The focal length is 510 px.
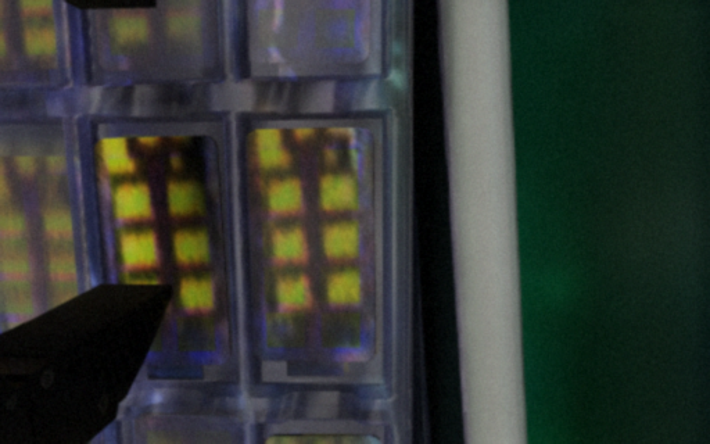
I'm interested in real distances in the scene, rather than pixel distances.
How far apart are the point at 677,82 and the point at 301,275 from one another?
24.9cm

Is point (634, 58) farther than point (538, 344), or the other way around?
point (538, 344)

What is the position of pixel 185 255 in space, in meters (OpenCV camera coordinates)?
(-0.070, 0.014, 0.209)

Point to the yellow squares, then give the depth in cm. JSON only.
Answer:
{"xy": [311, 275], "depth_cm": 20.7}

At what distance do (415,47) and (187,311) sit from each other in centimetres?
20.0

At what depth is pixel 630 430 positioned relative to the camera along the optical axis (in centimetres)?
32.6

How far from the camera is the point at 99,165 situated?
0.206 meters

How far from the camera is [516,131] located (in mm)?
305

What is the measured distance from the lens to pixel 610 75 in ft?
0.978

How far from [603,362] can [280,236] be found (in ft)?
0.770

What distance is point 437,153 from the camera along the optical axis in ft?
1.030

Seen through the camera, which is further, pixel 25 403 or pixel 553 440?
pixel 553 440

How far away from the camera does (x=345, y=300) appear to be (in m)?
0.208

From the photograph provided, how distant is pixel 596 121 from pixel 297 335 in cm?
21.8

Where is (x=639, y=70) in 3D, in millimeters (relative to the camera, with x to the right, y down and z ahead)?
(166, -88, 297)

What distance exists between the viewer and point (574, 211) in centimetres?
31.0

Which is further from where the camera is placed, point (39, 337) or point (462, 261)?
point (462, 261)

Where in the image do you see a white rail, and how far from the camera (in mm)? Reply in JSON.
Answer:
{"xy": [486, 393], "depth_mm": 325}

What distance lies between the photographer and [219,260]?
0.209m
